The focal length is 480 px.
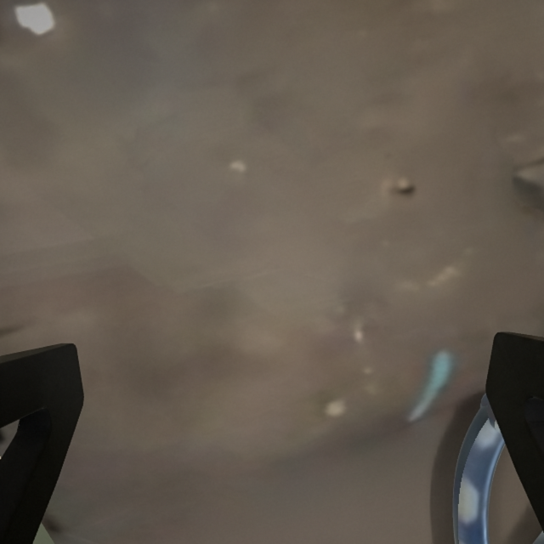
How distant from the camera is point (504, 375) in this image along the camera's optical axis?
0.304ft

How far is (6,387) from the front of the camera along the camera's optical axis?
0.07 meters

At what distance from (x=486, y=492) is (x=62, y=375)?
0.18 meters

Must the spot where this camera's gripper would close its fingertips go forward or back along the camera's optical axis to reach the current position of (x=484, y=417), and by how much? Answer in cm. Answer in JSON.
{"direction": "forward", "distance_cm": 9.0}

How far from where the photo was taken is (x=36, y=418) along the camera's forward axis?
3.44 inches

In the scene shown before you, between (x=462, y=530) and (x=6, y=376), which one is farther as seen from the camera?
(x=462, y=530)

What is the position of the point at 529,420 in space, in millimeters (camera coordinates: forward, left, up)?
(85, -45, -26)

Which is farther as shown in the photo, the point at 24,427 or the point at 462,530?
the point at 462,530

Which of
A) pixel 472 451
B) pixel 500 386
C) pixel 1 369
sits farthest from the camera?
pixel 472 451

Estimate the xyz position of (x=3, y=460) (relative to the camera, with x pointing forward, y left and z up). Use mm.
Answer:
(83, 46, -32)

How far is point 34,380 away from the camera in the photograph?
8.1 cm

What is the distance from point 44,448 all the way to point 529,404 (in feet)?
0.28

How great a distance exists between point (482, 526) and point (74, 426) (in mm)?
182

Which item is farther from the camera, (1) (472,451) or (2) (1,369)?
(1) (472,451)

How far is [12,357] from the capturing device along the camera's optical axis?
7.8 cm

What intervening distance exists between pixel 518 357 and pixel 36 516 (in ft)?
0.29

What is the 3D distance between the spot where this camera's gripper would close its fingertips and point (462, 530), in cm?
16.0

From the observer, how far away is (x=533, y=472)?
0.271 ft

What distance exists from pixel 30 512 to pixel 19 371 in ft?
0.08

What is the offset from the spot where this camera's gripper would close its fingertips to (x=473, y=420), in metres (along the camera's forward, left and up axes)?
(0.096, -0.079, -0.040)

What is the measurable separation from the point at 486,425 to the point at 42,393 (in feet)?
0.55

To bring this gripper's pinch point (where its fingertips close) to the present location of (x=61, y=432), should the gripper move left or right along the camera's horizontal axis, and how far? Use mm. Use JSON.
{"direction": "left", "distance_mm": 42}

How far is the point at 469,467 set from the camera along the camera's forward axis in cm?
19.5

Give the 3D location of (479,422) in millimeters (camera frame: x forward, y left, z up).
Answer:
(191, -82, -59)

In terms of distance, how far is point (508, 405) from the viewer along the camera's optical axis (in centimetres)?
9.1

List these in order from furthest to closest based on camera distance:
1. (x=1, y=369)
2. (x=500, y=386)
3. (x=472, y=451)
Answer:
1. (x=472, y=451)
2. (x=500, y=386)
3. (x=1, y=369)

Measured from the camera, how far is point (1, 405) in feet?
0.24
